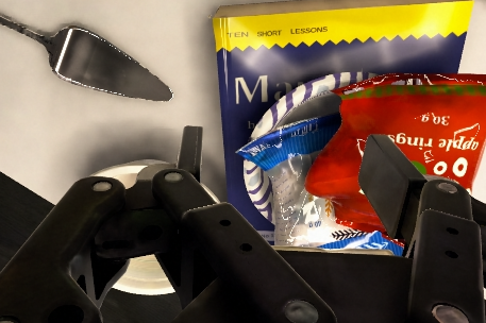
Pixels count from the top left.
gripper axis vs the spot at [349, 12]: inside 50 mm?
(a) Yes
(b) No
(b) No
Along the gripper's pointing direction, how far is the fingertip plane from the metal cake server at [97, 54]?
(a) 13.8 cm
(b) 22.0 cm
(b) 22.0 cm
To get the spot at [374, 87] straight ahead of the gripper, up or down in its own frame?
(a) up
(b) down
(b) down
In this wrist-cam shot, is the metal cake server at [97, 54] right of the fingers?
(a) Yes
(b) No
(b) No
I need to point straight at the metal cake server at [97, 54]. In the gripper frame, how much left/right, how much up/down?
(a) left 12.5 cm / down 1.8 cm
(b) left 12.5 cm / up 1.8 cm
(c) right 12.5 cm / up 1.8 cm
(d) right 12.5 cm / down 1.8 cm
(a) left 12.5 cm / down 1.8 cm
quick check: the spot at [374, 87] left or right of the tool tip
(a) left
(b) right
(b) right
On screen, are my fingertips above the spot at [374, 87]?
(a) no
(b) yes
(a) no
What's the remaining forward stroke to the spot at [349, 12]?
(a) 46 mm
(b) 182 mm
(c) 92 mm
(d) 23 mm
(b) 182 mm
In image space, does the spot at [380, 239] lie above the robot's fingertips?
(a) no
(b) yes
(a) no
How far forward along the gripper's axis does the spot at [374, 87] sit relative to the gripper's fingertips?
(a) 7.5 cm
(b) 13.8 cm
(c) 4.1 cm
(b) 13.8 cm
